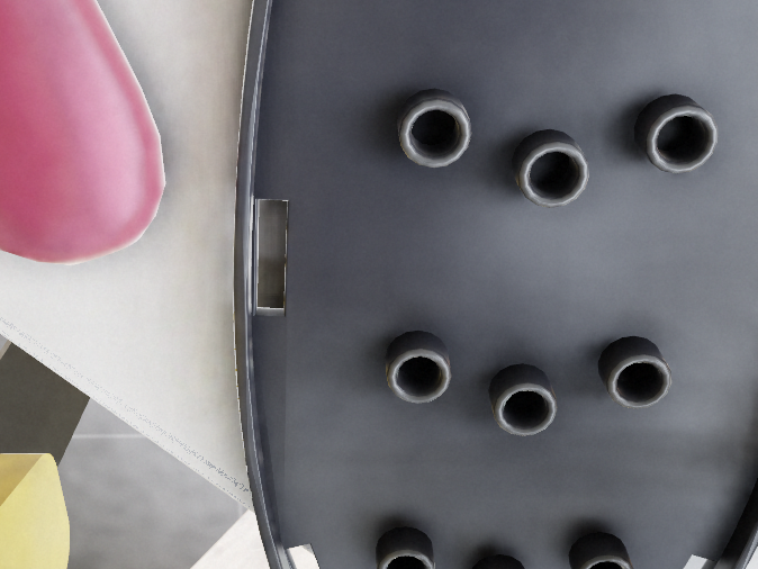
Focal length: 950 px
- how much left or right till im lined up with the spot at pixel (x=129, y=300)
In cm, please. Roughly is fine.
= 3 left
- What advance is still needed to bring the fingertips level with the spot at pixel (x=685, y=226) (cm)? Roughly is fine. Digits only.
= 1
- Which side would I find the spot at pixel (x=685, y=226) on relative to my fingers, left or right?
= right
